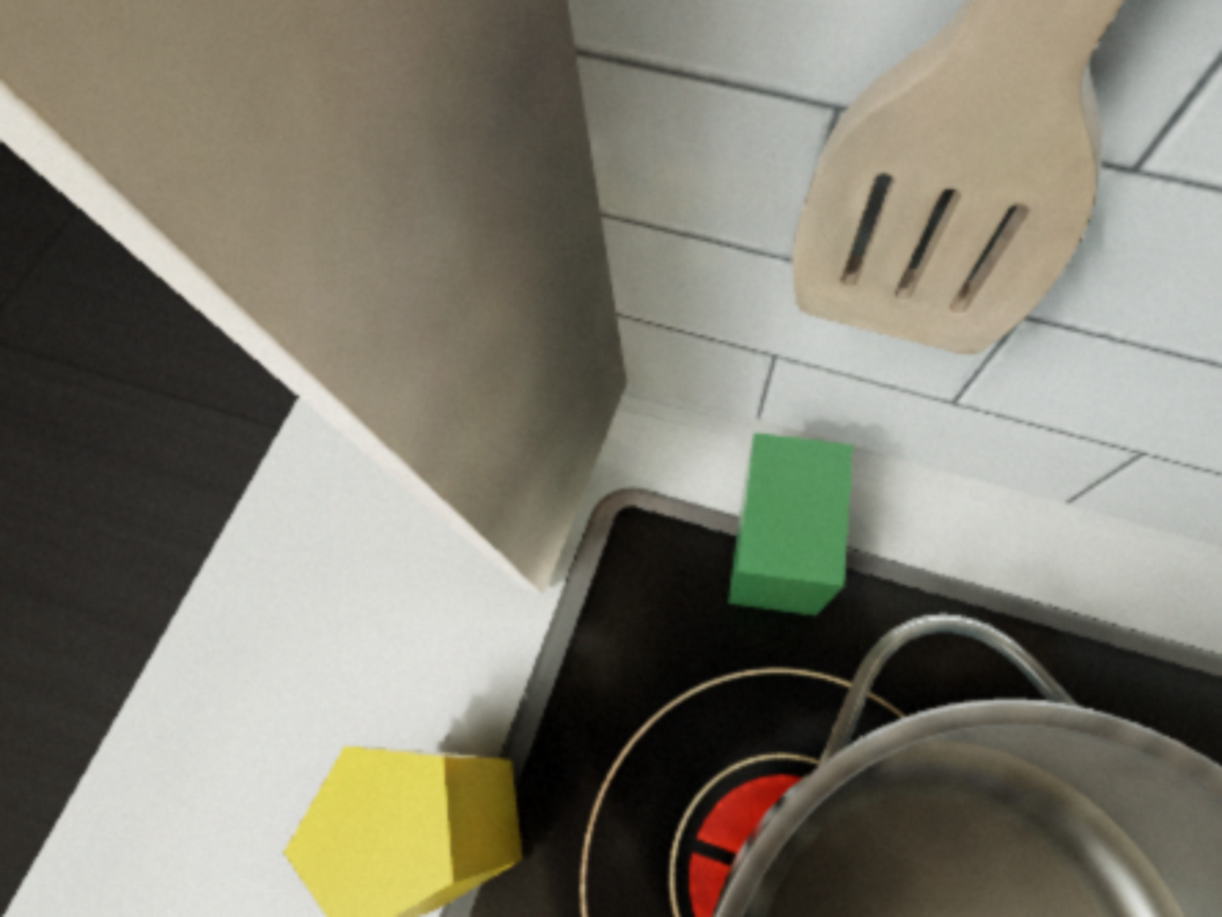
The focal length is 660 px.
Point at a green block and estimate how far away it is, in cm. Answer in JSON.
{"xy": [778, 484], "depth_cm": 16.8}
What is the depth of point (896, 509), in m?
0.21
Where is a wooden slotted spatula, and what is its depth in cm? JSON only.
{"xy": [981, 119], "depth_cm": 8.3}
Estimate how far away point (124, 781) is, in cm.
18.6
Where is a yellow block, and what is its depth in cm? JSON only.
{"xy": [363, 863], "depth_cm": 14.0}
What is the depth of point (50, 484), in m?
0.83
